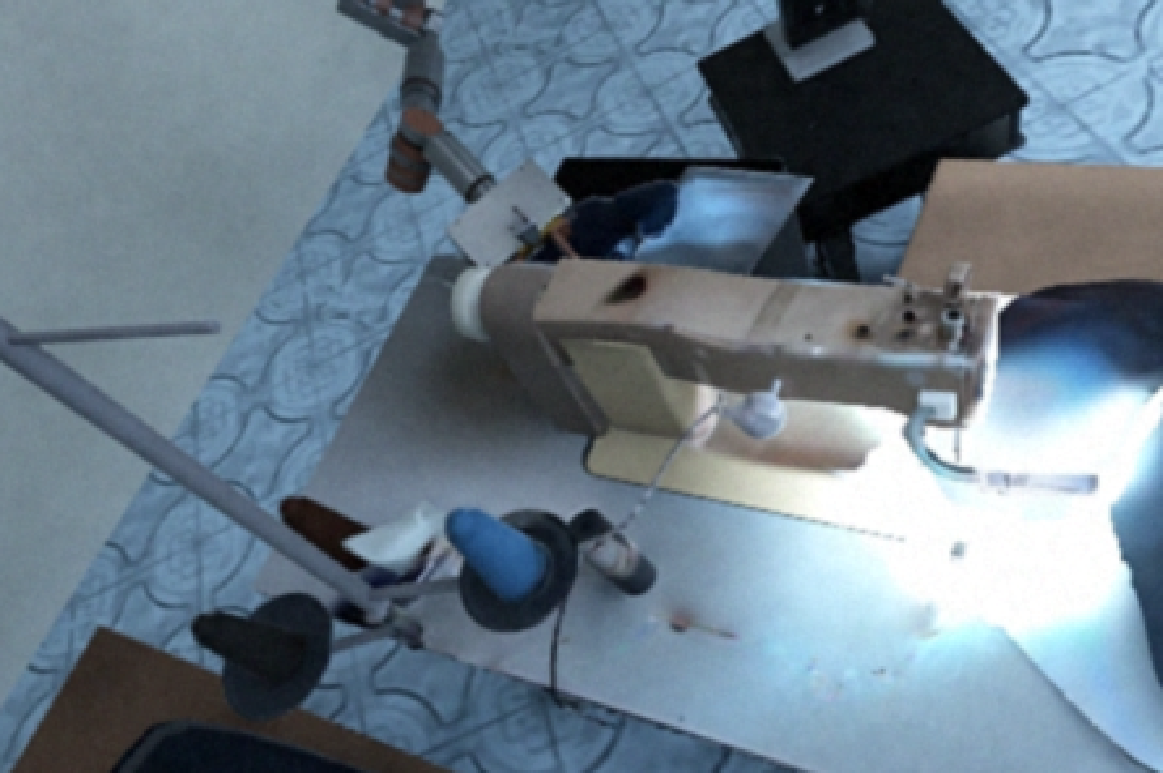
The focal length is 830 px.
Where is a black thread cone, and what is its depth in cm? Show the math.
Location: (280, 659)
Endpoints: (193, 634), (302, 661)
Apparent size = √((302 - 193)² + (661 - 634)²) = 112 px
Actual size ≈ 11.8 cm
Depth = focal length · actual size / apparent size = 830 · 11.8 / 112 = 87.4 cm
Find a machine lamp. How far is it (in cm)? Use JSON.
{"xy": [1064, 487], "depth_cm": 63.6}
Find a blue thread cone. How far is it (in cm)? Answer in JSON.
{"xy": [495, 552], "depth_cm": 70.2}
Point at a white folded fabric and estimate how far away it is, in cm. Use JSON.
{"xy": [388, 549], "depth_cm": 92.1}
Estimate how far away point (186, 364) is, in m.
2.38
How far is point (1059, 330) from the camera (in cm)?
83.6
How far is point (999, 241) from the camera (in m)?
1.21
